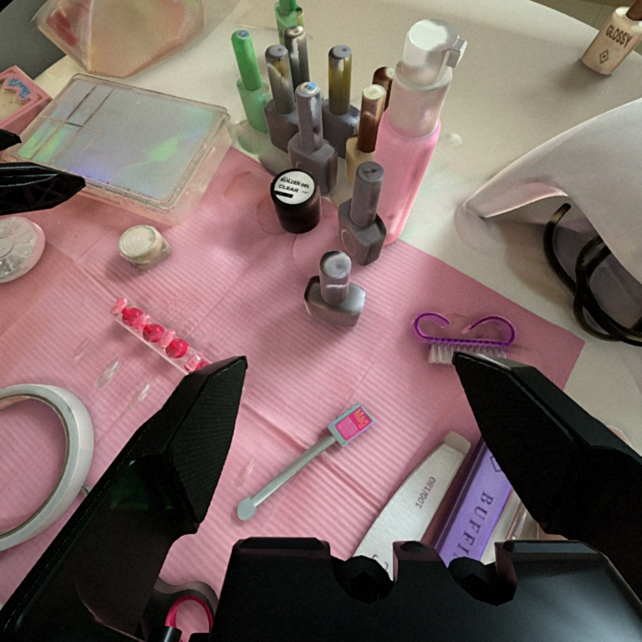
Determine whether the gripper is lined up with the grey magnet stick at x=342, y=434 to a tolerance of 3.5 cm. Yes or no? -> no
Suppose you drive the end effector forward by 9 cm. Would you still come up short of the purple nail brush at x=437, y=352? Yes or no? -> no
Give the distance from the end effector fingertips to the white tape roll at x=58, y=399. Use centimetres. -> 20.0
Horizontal alignment with the flat rectangular case at x=160, y=131 requires moving which way, left or right? -> left
